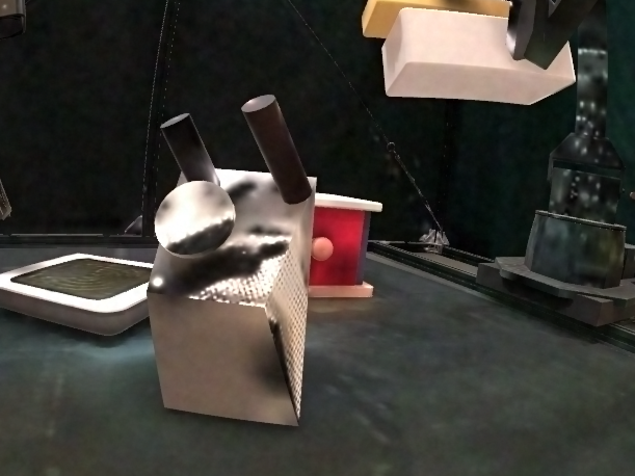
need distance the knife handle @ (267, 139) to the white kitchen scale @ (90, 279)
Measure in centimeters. 24
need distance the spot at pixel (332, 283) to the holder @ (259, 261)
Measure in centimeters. 29
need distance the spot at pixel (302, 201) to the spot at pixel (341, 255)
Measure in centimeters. 27
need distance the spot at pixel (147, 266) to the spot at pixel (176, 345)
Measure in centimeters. 23
